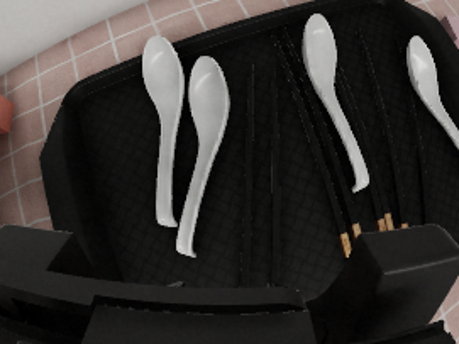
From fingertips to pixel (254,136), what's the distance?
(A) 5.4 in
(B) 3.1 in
A
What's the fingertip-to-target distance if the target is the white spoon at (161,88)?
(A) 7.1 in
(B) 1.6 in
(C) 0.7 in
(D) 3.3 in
A
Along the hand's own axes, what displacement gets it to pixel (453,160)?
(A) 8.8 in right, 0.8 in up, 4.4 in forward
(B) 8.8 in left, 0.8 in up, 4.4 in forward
A
